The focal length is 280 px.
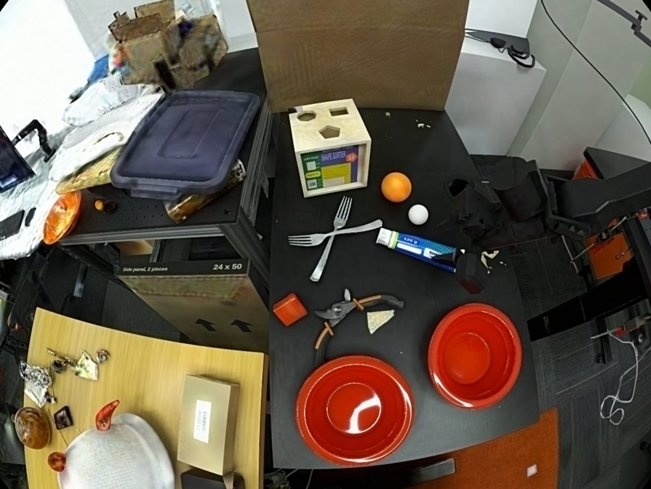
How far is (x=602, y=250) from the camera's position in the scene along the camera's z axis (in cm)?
120.7

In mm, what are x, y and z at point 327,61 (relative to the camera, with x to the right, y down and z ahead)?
(4, -450, 579)

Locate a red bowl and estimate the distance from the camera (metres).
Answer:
(366,423), 0.380 metres

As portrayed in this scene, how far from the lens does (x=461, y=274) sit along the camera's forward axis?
349 mm

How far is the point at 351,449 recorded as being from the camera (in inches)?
13.32

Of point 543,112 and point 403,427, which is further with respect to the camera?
point 543,112

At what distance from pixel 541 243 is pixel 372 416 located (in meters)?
1.518

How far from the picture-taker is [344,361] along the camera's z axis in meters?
0.387

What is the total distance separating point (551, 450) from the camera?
2.485 ft

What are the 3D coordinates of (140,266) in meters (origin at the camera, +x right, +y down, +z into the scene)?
(-0.508, 0.061, 0.636)

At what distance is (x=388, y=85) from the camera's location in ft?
2.108

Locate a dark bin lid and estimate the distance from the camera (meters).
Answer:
(197, 133), 0.525 meters

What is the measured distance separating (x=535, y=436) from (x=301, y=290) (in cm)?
138.0

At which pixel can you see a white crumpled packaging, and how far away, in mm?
(105, 100), 429 mm

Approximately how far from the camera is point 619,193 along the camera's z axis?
0.186 meters

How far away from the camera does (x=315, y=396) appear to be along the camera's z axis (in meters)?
0.378

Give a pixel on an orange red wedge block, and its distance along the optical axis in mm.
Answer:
(291, 312), 455 mm

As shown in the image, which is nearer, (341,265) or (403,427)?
(403,427)

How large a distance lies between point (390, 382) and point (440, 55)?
2.395 feet

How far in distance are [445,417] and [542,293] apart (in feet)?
4.052

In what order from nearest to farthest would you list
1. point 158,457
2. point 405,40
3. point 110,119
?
1. point 158,457
2. point 110,119
3. point 405,40
